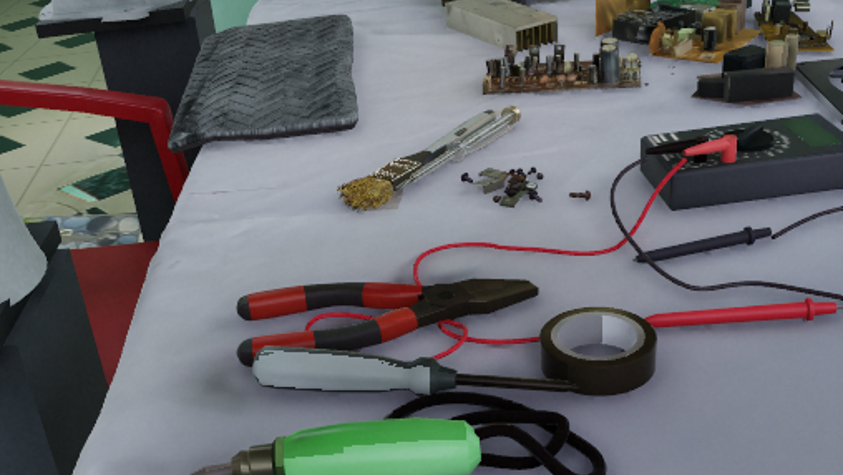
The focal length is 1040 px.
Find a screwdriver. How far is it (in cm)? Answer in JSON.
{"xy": [306, 361], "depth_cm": 58.0}
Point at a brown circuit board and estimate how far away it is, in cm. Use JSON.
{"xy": [555, 72], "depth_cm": 99.2}
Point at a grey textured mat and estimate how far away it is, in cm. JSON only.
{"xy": [284, 92], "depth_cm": 100.1}
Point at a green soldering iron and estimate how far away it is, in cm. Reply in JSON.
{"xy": [394, 452], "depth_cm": 49.3}
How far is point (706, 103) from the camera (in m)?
0.89
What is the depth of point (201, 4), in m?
1.44
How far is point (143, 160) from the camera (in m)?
1.49
